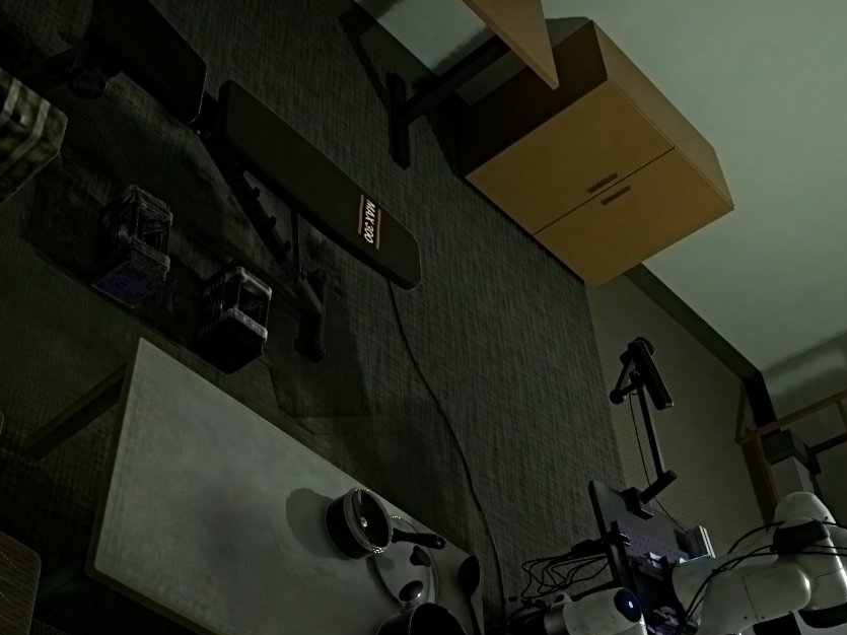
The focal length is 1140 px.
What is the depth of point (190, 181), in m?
3.614
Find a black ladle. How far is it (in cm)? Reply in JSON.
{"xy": [469, 566], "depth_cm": 279.3}
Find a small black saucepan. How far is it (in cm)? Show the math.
Pixel: (349, 548)
Edges: (331, 501), (358, 559)
Apparent size = sqrt((358 - 331)**2 + (559 - 501)**2) = 64 px
Real size ~ 14.0 cm
Depth = focal length * real size / apparent size = 1140 * 14.0 / 64 = 249.4 cm
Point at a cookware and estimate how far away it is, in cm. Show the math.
Pixel: (363, 526)
Edges: (352, 488), (383, 550)
Apparent size = sqrt((383 - 352)**2 + (550 - 488)**2) = 69 px
Real size ~ 15.1 cm
Depth = focal length * real size / apparent size = 1140 * 15.1 / 69 = 249.5 cm
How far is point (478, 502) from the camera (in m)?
3.885
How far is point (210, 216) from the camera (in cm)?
359.8
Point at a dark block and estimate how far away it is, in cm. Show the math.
Pixel: (144, 222)
Edges: (127, 305), (140, 187)
Apparent size = sqrt((140 - 127)**2 + (305 - 187)**2) = 119 px
Real size ~ 32.8 cm
Depth = focal length * real size / apparent size = 1140 * 32.8 / 119 = 314.2 cm
